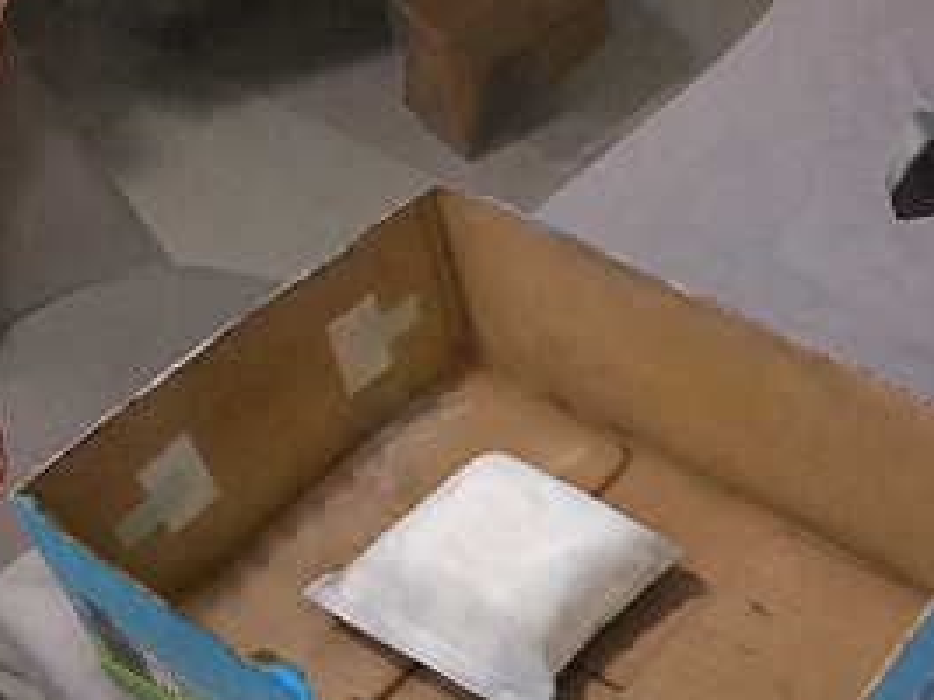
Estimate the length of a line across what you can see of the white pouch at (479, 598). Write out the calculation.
Actual size ~ 10.4 cm
Opposite edges: (438, 671), (551, 476)
Size in pixels = sqrt((551 - 438)**2 + (671 - 476)**2) = 225 px
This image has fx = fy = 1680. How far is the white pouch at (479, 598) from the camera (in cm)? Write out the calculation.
Depth = focal length * actual size / size in pixels = 1680 * 10.4 / 225 = 77.7 cm
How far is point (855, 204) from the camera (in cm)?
96.1
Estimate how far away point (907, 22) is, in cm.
108.0
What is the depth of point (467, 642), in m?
0.73
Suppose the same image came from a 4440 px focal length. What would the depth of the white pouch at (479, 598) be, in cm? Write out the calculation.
Depth = focal length * actual size / size in pixels = 4440 * 10.4 / 225 = 205.2 cm
